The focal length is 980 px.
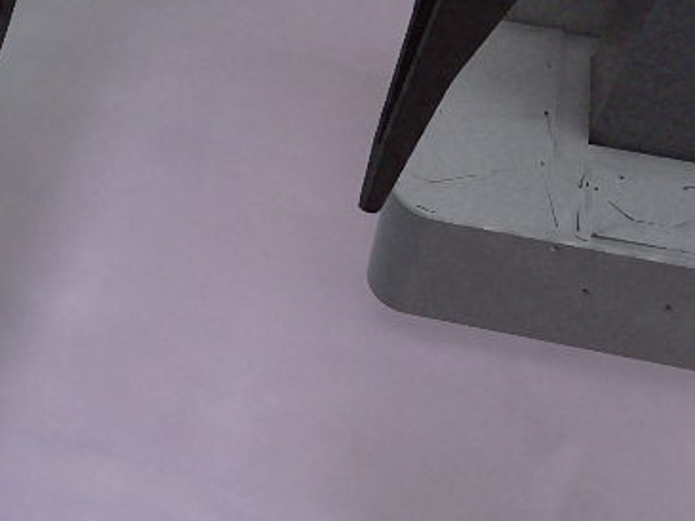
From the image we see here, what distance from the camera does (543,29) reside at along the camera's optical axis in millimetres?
1071

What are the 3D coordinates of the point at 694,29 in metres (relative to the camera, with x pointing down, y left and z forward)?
(-0.196, -0.291, 0.854)

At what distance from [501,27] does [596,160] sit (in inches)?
7.48

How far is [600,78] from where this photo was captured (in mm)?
996

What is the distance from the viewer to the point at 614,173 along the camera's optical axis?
976mm

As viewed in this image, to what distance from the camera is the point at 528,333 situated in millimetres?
1078

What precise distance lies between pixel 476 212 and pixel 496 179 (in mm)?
44

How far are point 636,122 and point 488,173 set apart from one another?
0.147 m

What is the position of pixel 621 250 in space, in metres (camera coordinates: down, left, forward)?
(-0.011, -0.249, 0.929)

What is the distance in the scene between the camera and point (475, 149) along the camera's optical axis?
975 millimetres

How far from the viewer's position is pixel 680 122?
0.951 metres

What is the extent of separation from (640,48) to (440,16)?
0.749 meters

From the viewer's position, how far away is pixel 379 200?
209 mm

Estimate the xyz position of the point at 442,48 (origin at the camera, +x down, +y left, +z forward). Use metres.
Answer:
(-0.042, -0.019, 0.194)

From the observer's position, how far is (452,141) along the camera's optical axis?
97.7cm

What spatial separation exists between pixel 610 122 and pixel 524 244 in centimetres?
14.8

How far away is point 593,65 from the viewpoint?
104.3 cm
